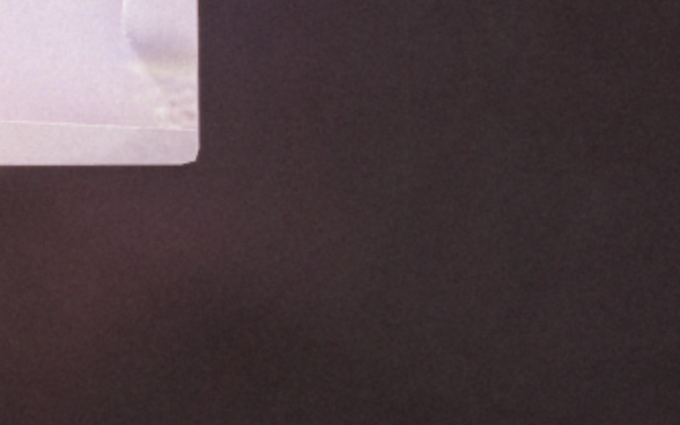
Estimate how far from the lens the point at (632, 299) is. Give it in inches. Number only. Answer: 4.4
If I'm looking through this camera, how far away is the point at (329, 334)? Give it in inches. Number only. Answer: 4.2
Checking: how far is the point at (533, 43) from my camera right now? Give it in inches. Number only. Answer: 4.7
From this vantage point, how far off is the point at (464, 413)? Give it in inches. Number only. Answer: 4.2
Give the depth of the point at (433, 160) relative to the camera. Give it in inches. Number only. Answer: 4.5
What's the distance from my viewpoint to the point at (176, 287)? Give it in inches. Number only. Answer: 4.3
Need depth of the point at (435, 178) from the camera. Give it in inches. Number only. Answer: 4.5
Estimate the true distance between the point at (632, 299) and the point at (176, 287). Give it in inches. Number only. Answer: 1.1
